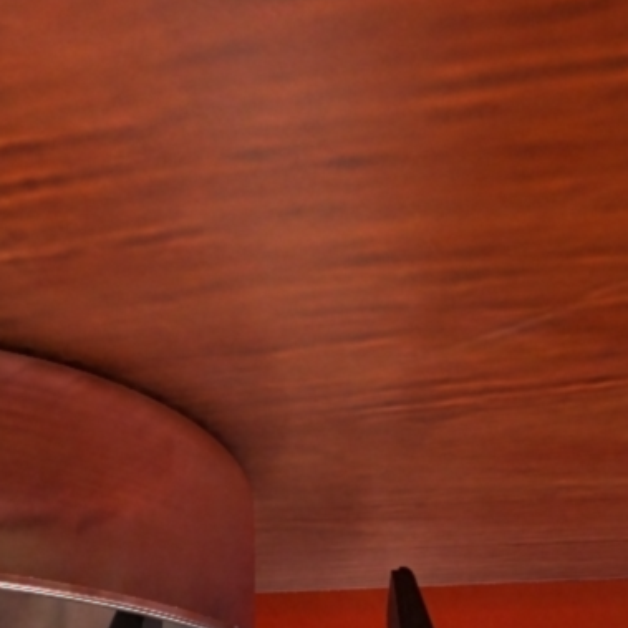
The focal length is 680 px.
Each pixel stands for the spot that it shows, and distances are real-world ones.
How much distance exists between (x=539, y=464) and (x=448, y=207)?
6.4 cm

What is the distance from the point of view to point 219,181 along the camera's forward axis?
6.2 cm

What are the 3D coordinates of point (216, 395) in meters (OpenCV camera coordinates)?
(-0.014, 0.011, 0.094)

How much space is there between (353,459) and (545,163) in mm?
65

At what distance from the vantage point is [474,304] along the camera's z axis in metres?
0.078

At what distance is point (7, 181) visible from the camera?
2.45 inches

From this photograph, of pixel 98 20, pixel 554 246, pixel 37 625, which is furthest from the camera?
pixel 37 625

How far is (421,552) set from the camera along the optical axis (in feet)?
0.496

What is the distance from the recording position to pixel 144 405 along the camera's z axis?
8.8 centimetres

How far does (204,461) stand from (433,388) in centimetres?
3.3

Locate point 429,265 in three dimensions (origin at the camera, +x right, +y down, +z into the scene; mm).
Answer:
(12, -5, 72)

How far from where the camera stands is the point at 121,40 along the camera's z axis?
2.00 inches

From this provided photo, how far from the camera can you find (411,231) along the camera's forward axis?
0.223 ft

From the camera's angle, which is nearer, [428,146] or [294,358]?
[428,146]

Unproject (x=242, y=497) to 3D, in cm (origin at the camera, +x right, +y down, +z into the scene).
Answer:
(-1.1, 2.8, 10.3)

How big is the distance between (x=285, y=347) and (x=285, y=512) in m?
0.058

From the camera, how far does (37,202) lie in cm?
6.4

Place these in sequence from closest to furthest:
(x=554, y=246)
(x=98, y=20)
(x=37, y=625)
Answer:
(x=98, y=20) < (x=554, y=246) < (x=37, y=625)

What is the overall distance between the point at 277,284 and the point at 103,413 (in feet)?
0.092

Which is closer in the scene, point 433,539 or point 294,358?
point 294,358

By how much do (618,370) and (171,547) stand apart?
2.40 inches

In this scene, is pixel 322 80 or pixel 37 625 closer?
pixel 322 80

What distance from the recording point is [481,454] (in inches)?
4.34
